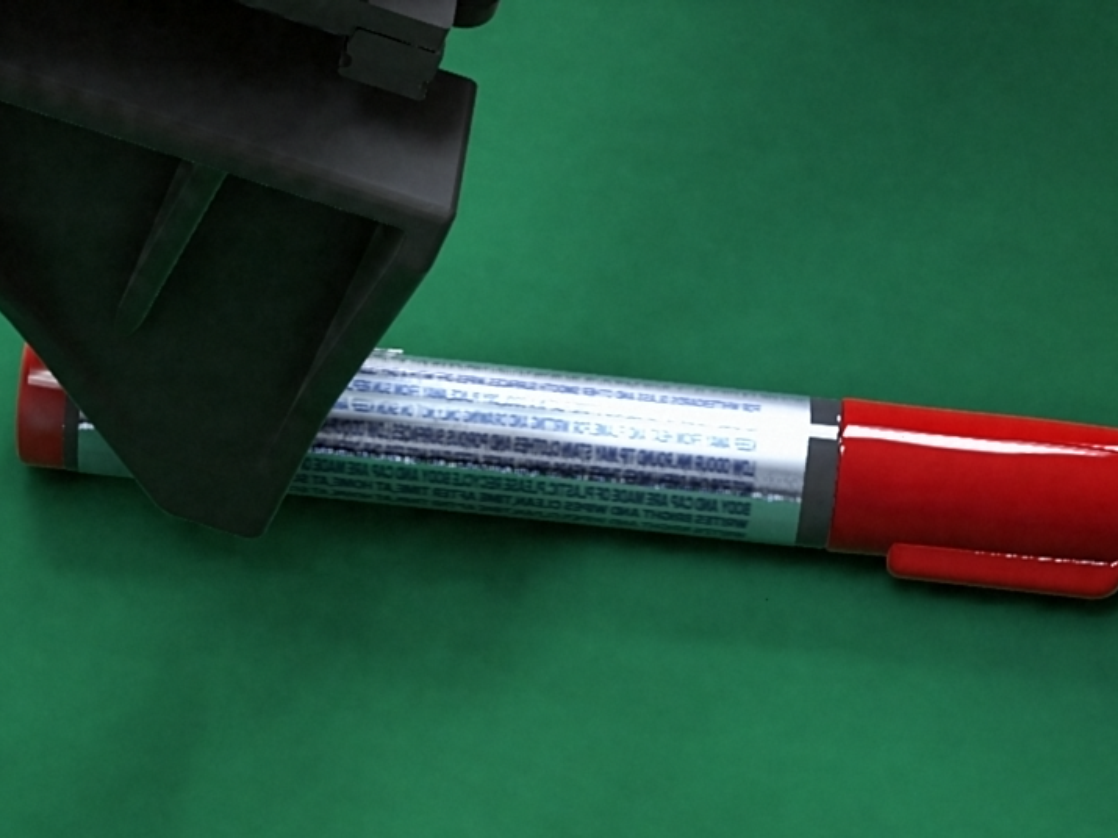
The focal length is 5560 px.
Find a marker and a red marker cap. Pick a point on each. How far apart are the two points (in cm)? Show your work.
Marker: pixel (543, 451), depth: about 62.6 cm
Red marker cap: pixel (957, 487), depth: about 62.3 cm
Gap across the image: about 4.6 cm
Depth gap = 62.6 - 62.3 = 0.3 cm
Total distance = sqrt(gap across the image^2 + depth gap^2) = sqrt(4.6^2 + 0.3^2) = 4.6 cm
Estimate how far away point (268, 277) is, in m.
0.584
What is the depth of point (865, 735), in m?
0.618
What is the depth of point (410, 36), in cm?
53.9
